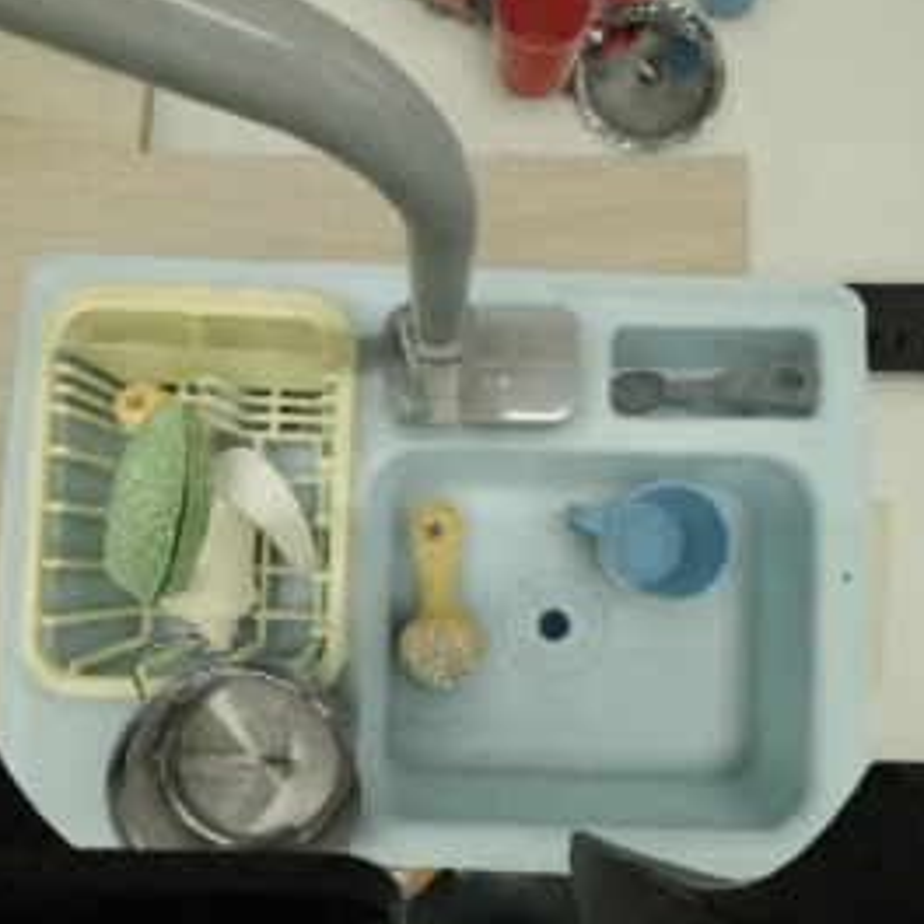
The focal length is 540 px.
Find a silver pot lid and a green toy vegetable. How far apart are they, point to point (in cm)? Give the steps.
Silver pot lid: pixel (638, 71), depth ≈ 34.9 cm
Green toy vegetable: pixel (169, 446), depth ≈ 23.3 cm
Difference in the image plane ≈ 35.9 cm
Depth difference = 34.9 - 23.3 = 11.6 cm
Distance = sqrt(difference in the image plane^2 + depth difference^2) = sqrt(35.9^2 + 11.6^2) = 37.7 cm
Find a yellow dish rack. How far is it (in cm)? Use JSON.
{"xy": [124, 316], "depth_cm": 24.9}
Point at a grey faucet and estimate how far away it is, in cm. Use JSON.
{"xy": [260, 47], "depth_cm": 8.0}
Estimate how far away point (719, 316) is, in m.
0.247
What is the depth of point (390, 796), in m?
0.256
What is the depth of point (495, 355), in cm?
23.1
